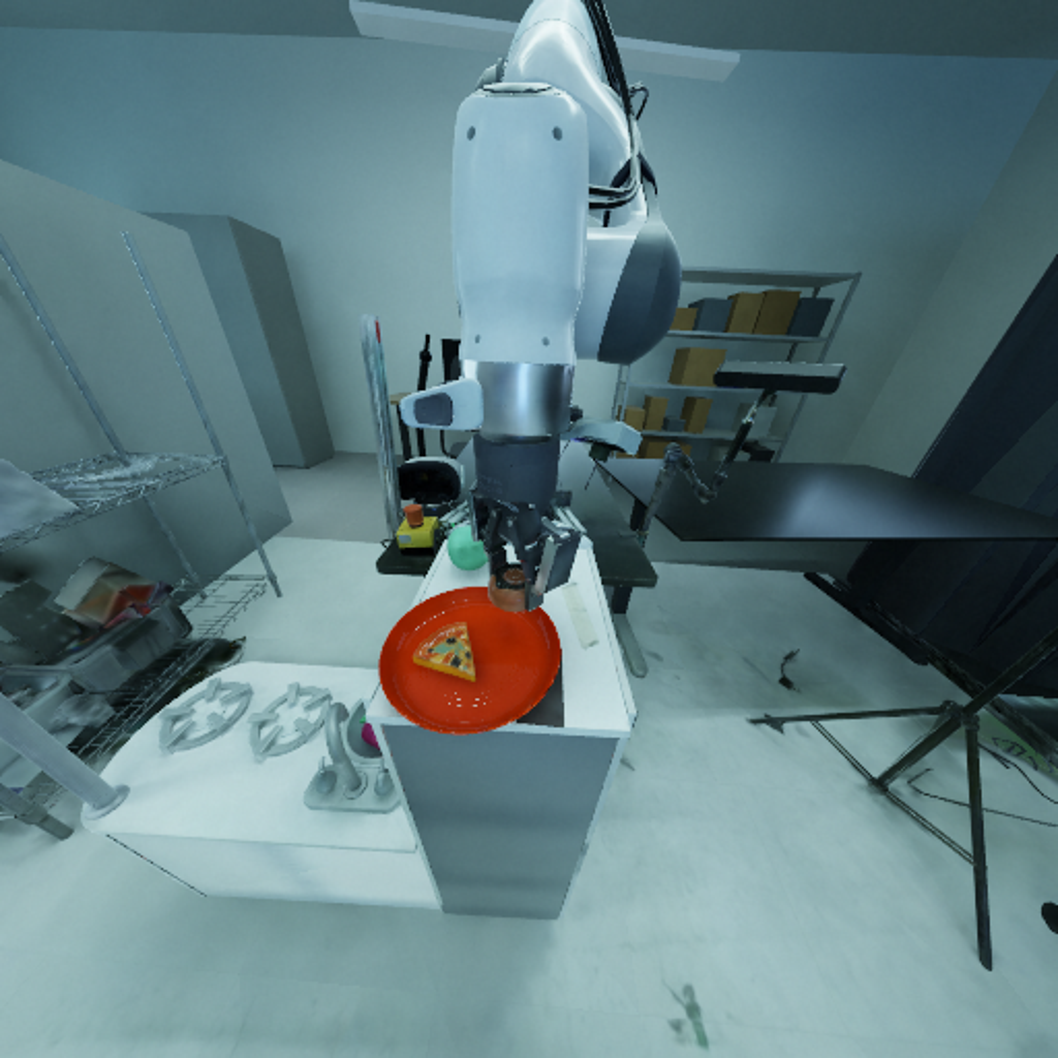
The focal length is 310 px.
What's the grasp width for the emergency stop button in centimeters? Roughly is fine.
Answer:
9 centimetres.
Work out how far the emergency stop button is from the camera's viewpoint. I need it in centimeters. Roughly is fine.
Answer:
66 centimetres.
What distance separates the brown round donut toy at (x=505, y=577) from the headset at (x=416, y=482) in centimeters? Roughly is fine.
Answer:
60 centimetres.
